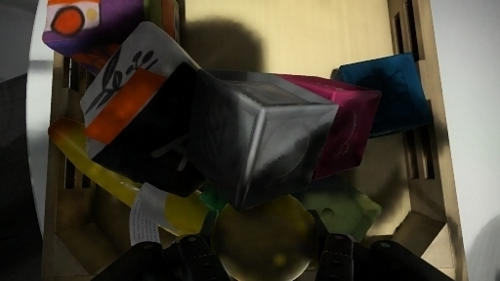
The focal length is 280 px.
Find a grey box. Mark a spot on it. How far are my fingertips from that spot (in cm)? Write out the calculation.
Where the fingertips would meet: pixel (262, 223), depth ≈ 17.6 cm
Grey box: pixel (246, 126), depth ≈ 12.3 cm
Forward = object depth - fingertip depth = 12.3 - 17.6 = -5.3 cm
Right of the fingertips ≈ -0.9 cm
Down from the fingertips ≈ -6.0 cm
Distance = √(forward² + right² + down²) = √((-5.3)² + (-0.9)² + (-6.0)²) = 8.1 cm
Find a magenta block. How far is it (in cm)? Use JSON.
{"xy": [345, 146], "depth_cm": 17.6}
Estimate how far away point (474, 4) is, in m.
0.261
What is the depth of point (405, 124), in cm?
19.3
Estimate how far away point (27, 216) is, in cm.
103.9
